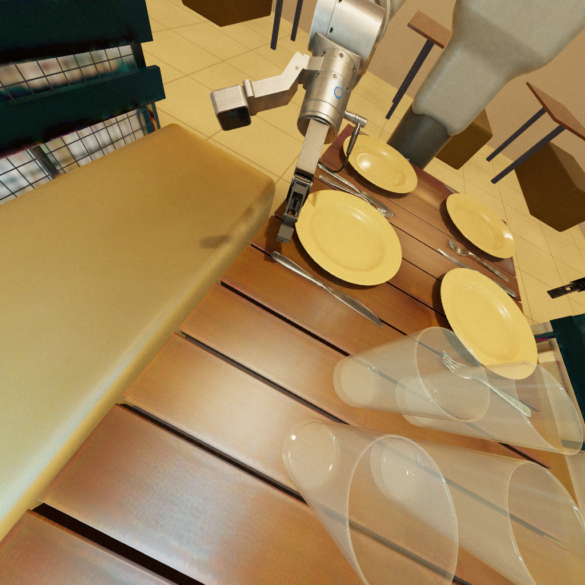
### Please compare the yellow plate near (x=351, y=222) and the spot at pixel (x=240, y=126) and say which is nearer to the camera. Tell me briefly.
The spot at pixel (x=240, y=126) is in front.

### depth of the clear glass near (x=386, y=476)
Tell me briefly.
It's about 6.8 inches away.

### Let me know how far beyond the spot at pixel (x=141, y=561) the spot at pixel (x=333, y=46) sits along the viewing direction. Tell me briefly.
2.4 inches behind.

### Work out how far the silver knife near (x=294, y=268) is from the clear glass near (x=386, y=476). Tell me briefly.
About 10.7 inches.

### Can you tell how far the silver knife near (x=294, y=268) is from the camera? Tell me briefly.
It's roughly 13.6 inches from the lens.

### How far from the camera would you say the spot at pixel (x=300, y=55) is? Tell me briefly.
9.8 inches.

